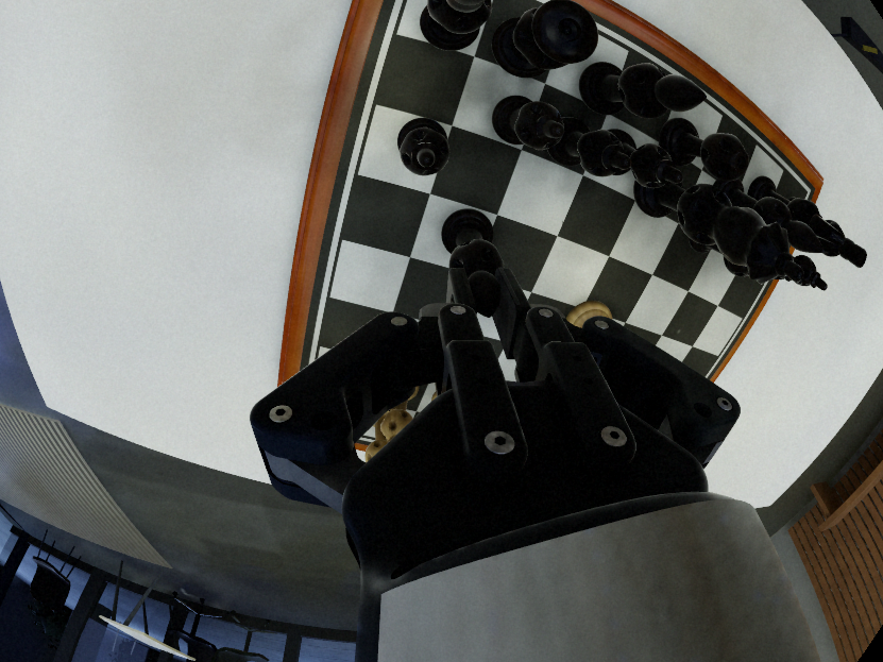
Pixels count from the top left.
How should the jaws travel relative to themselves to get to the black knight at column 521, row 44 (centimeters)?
Head 1.5 cm to the right, 10.4 cm up and 1.8 cm forward.
